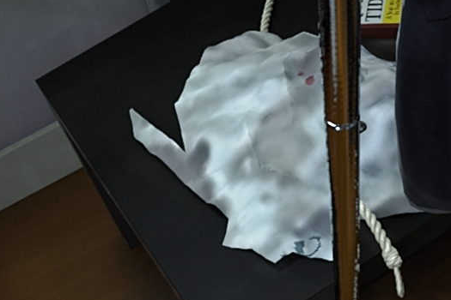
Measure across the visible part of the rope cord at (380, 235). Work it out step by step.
Real size ≈ 9.4 cm
Endpoints: (367, 206), (403, 285)
Size in the image = √((403 - 367)² + (285 - 206)²) = 87 px
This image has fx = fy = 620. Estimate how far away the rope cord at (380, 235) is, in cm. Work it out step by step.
Depth = focal length · real size / size in the image = 620 · 9.4 / 87 = 67.0 cm
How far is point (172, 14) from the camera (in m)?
0.980
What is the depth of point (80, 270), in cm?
131.8
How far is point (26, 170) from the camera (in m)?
1.410
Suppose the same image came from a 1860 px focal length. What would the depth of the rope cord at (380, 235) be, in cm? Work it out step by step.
Depth = focal length · real size / size in the image = 1860 · 9.4 / 87 = 201.0 cm
